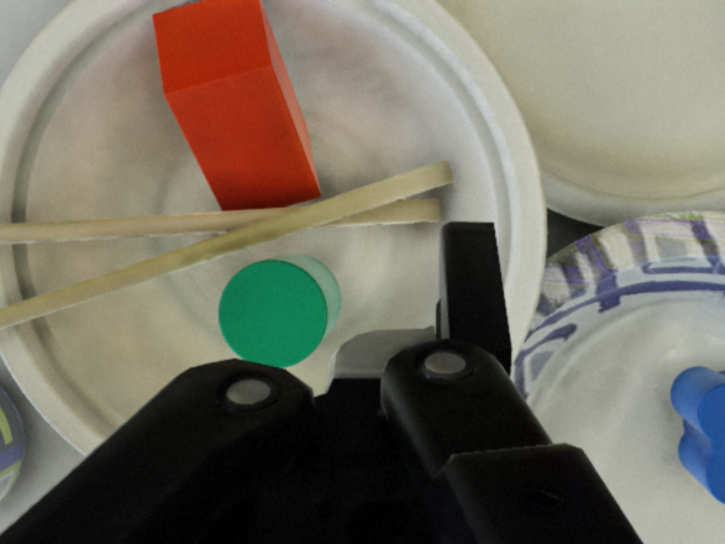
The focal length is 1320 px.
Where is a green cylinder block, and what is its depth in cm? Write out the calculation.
Location: (301, 314)
Endpoints: (241, 269), (317, 346)
Apparent span = √((317 − 241)² + (346 − 269)²) = 108 px
Actual span ≈ 2.9 cm
Distance = focal length × actual span / apparent span = 1320 × 2.9 / 108 = 35.4 cm
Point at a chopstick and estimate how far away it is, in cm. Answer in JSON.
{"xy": [409, 186], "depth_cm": 38.8}
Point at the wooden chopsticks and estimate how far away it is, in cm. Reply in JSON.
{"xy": [152, 228], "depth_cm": 36.5}
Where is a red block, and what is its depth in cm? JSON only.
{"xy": [198, 58], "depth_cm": 34.5}
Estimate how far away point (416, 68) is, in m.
0.368
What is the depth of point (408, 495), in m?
0.125
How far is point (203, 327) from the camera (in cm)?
41.3
